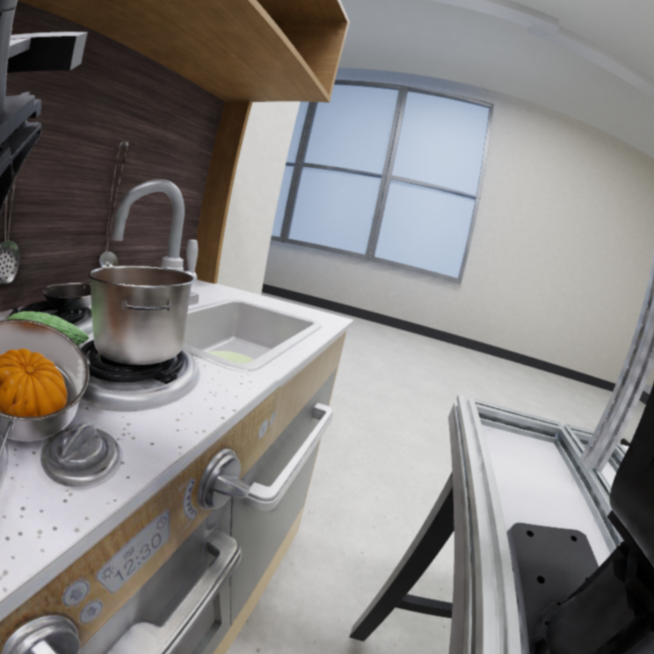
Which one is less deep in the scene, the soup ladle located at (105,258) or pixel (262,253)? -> the soup ladle located at (105,258)
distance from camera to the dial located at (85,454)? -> 131mm
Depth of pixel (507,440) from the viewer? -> 286mm
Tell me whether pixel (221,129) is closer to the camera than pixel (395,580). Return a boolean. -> false
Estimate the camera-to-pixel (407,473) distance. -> 1089mm
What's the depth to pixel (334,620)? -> 507mm
